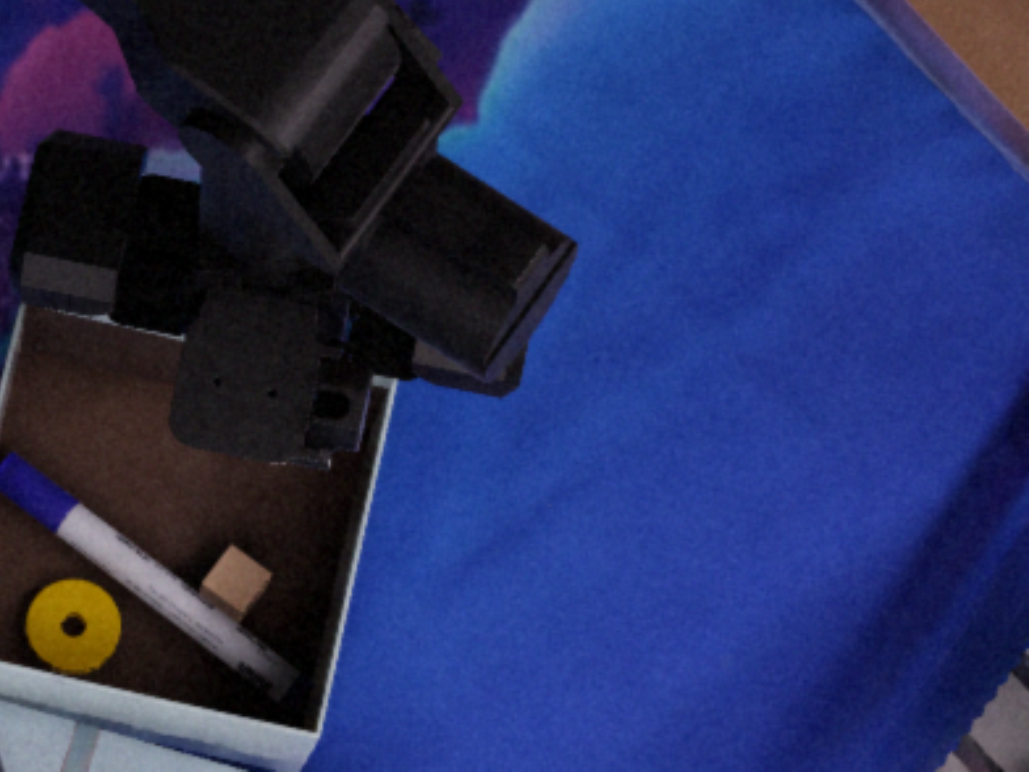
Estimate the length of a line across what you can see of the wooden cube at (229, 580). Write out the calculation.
Actual size ≈ 2.1 cm
Opposite edges: (212, 567), (256, 600)
Apparent size = √((256 - 212)² + (600 - 567)²) = 55 px
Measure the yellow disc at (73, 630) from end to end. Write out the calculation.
Actual size ≈ 3.6 cm
Opposite edges: (73, 580), (73, 674)
Apparent size = 674 - 580 = 94 px
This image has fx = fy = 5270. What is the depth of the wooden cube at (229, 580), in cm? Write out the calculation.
Depth = focal length × actual size / apparent size = 5270 × 2.1 / 55 = 201.2 cm
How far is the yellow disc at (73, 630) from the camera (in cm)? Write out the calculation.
Depth = focal length × actual size / apparent size = 5270 × 3.6 / 94 = 201.8 cm
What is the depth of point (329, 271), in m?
1.74
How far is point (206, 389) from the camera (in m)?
1.83
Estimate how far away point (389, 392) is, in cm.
198.2
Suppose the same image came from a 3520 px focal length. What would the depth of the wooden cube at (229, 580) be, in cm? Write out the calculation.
Depth = focal length × actual size / apparent size = 3520 × 2.1 / 55 = 134.4 cm
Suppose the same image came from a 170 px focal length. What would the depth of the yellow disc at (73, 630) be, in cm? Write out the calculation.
Depth = focal length × actual size / apparent size = 170 × 3.6 / 94 = 6.5 cm
